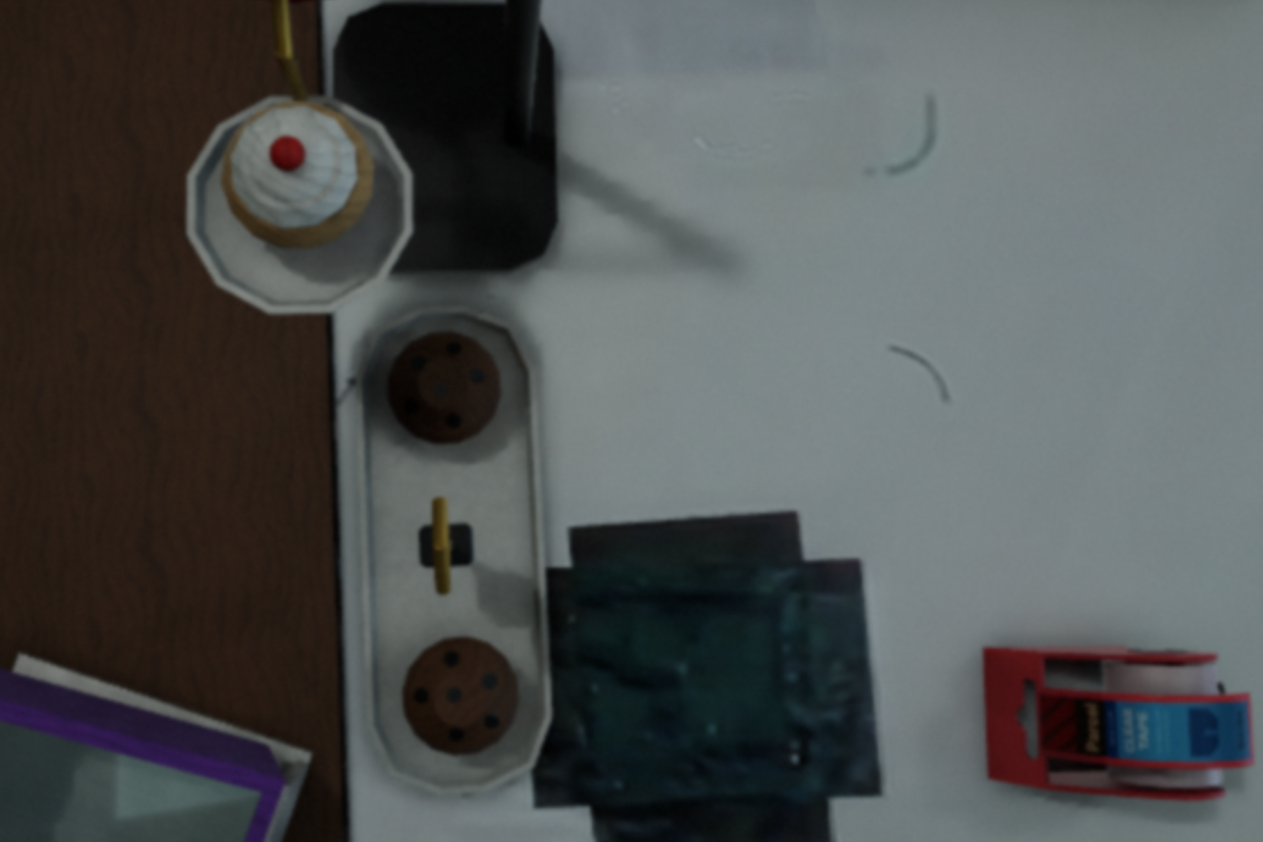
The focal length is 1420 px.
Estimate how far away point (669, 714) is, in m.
0.628
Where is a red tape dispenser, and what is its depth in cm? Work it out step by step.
Position in the image: (1147, 721)
Edge pixels: (986, 715), (1251, 728)
Size in the image = sqrt((1251 - 986)**2 + (728 - 715)**2) = 265 px
Actual size ~ 10.8 cm
Depth = focal length * actual size / size in the image = 1420 * 10.8 / 265 = 57.9 cm
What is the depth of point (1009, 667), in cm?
62.6
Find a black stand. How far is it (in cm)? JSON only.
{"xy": [388, 66], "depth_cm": 64.4}
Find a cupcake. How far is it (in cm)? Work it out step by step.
Position in the image: (325, 178)
Edge pixels: (227, 200), (366, 149)
Size in the image = sqrt((366 - 227)**2 + (200 - 149)**2) = 148 px
Actual size ~ 4.7 cm
Depth = focal length * actual size / size in the image = 1420 * 4.7 / 148 = 45.1 cm
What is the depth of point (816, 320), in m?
0.654
